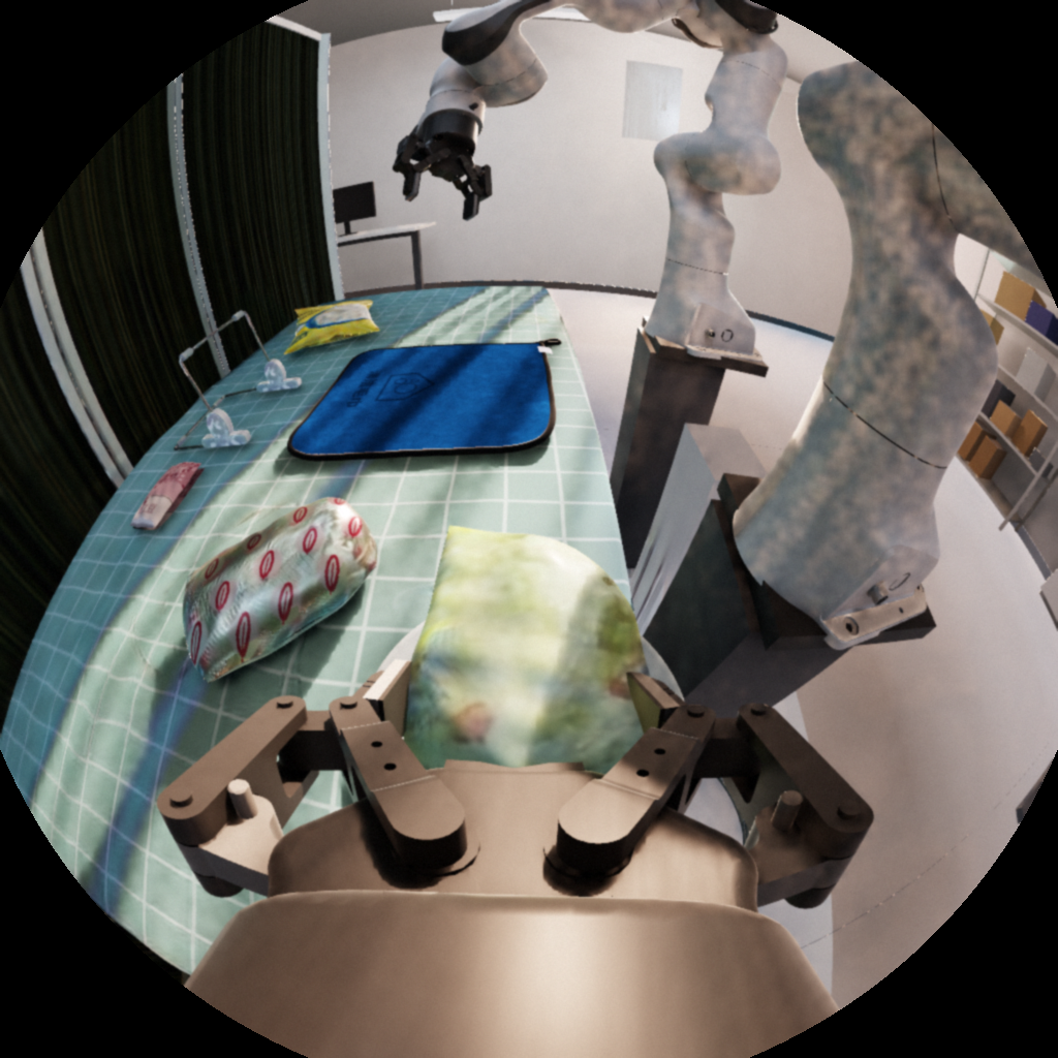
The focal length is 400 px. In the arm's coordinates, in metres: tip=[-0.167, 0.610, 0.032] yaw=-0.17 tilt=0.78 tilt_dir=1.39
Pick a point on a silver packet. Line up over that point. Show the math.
Silver packet: at (310, 562)
Going straight down, the gripper lands at: (517, 730)
Offset right in the picture ≈ -0.137 m
Offset up in the picture ≈ 0.086 m
Picture right, in the arm's axes = (cos(yaw), sin(yaw)) = (cos(-0.17), sin(-0.17)) = (0.986, -0.169)
Picture up, in the arm's axes = (-sin(yaw), cos(yaw)) = (0.169, 0.986)
Move = offset right × picture right + offset up × picture up = -0.137 × (0.986, -0.169) + 0.086 × (0.169, 0.986) = (-0.121, 0.108) m
Target = tip + move = (-0.167, 0.610) + (-0.121, 0.108) = (-0.288, 0.718) m
Distance to move = √((-0.121)² + 0.108²) = 0.162 m
Lined up to begin with (within 0.02 m)? 0.162 ≥ 0.02, so no
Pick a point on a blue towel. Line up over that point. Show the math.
Blue towel: at (516, 410)
Going straight down, the gripper lands at: (517, 730)
Offset right in the picture ≈ -0.008 m
Offset up in the picture ≈ 0.323 m
Picture right, in the arm's axes = (cos(yaw), sin(yaw)) = (cos(-0.17), sin(-0.17)) = (0.986, -0.169)
Picture up, in the arm's axes = (-sin(yaw), cos(yaw)) = (0.169, 0.986)
Move = offset right × picture right + offset up × picture up = -0.008 × (0.986, -0.169) + 0.323 × (0.169, 0.986) = (0.047, 0.320) m
Target = tip + move = (-0.167, 0.610) + (0.047, 0.320) = (-0.120, 0.930) m
Distance to move = √(0.047² + 0.320²) = 0.323 m
Lined up to begin with (within 0.02 m)? 0.323 ≥ 0.02, so no
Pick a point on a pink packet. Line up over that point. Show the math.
Pink packet: at (172, 497)
Going straight down, the gripper lands at: (517, 730)
Offset right in the picture ≈ -0.383 m
Offset up in the picture ≈ 0.180 m
Picture right, in the arm's axes = (cos(yaw), sin(yaw)) = (cos(-0.17), sin(-0.17)) = (0.986, -0.169)
Picture up, in the arm's axes = (-sin(yaw), cos(yaw)) = (0.169, 0.986)
Move = offset right × picture right + offset up × picture up = -0.383 × (0.986, -0.169) + 0.180 × (0.169, 0.986) = (-0.347, 0.242) m
Target = tip + move = (-0.167, 0.610) + (-0.347, 0.242) = (-0.514, 0.852) m
Distance to move = √((-0.347)² + 0.242²) = 0.423 m
Lined up to begin with (within 0.02 m)? 0.423 ≥ 0.02, so no
